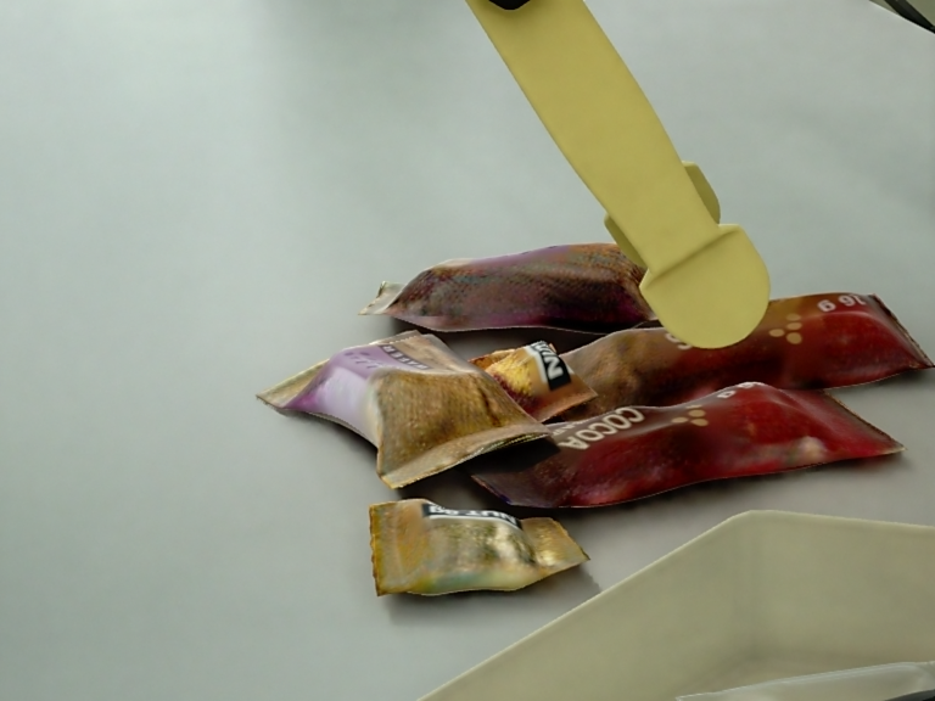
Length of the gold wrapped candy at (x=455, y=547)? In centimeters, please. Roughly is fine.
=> 4
